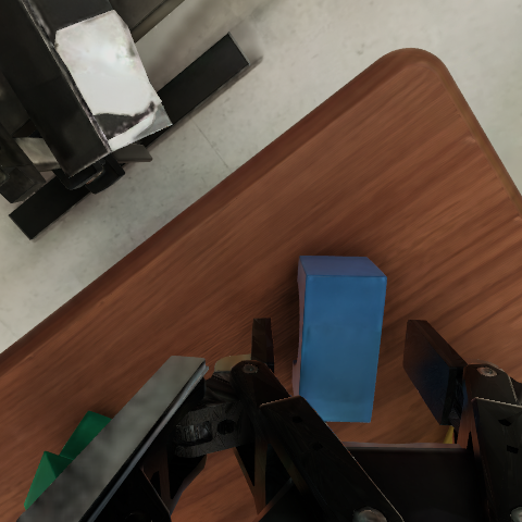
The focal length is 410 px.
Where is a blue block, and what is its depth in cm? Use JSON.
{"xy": [324, 352], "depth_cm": 15.2}
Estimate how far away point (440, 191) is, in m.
0.166
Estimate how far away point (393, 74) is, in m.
0.155
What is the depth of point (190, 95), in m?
0.824
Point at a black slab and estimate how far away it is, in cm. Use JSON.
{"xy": [84, 66], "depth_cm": 18.1}
